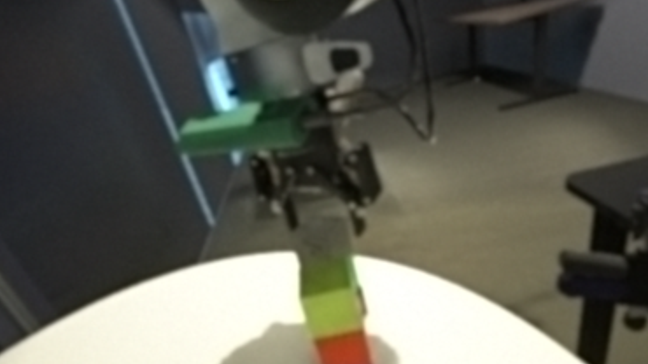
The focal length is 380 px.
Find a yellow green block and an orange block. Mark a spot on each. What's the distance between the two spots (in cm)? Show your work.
Yellow green block: at (321, 284), depth ≈ 35.4 cm
Orange block: at (351, 357), depth ≈ 38.0 cm
Difference in the image plane ≈ 8.4 cm
Depth difference = 38.0 − 35.4 = 2.6 cm
Straight-line distance = √(difference in the image plane² + depth difference²) = √(8.4² + 2.6²) = 8.8 cm
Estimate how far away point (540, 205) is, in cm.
190.4
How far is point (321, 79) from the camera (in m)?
0.344
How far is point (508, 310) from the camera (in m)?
1.379
